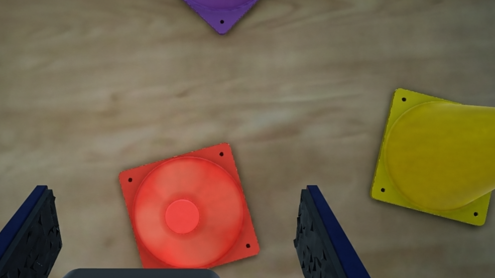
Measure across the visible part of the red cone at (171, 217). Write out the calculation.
Physical size: about 12.8 cm
Edges: (132, 229), (244, 197)
Apparent size = sqrt((244 - 132)^2 + (229 - 197)^2) = 116 px
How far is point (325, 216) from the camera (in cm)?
13.9
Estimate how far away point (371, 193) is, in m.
0.485
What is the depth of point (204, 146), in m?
0.494
